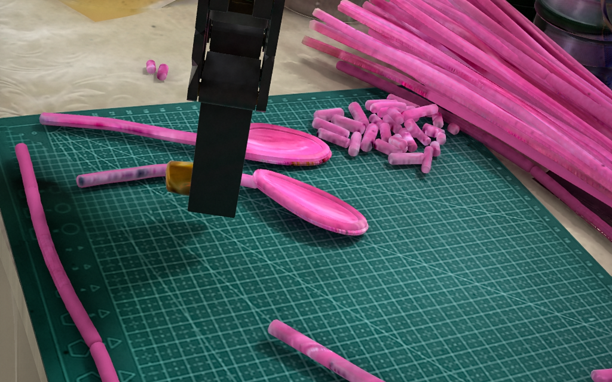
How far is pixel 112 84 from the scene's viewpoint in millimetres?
582

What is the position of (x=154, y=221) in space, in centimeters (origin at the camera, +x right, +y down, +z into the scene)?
(-7.7, 1.5, 47.8)

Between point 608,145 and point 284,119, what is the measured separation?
192 millimetres

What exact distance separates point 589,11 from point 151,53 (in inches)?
11.67

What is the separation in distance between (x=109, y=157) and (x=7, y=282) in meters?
0.086

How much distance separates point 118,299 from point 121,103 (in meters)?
0.173

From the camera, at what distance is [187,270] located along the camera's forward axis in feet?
1.483

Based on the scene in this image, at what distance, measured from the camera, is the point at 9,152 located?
0.503 meters

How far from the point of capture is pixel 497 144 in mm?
585

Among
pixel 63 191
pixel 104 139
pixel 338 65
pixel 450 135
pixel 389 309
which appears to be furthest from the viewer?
pixel 338 65

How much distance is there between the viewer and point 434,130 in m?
0.578

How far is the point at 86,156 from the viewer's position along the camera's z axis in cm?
51.2

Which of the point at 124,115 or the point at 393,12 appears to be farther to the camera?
the point at 393,12

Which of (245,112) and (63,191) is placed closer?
(245,112)

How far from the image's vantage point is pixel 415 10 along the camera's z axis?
62.7cm

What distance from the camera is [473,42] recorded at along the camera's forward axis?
0.615 metres

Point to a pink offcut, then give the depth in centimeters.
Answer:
(354, 108), 58.9 centimeters

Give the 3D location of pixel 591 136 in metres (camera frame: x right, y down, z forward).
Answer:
(0.167, -0.032, 0.551)

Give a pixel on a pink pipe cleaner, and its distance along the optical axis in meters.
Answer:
[42, 226], 0.448 meters

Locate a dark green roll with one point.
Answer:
[581,27]
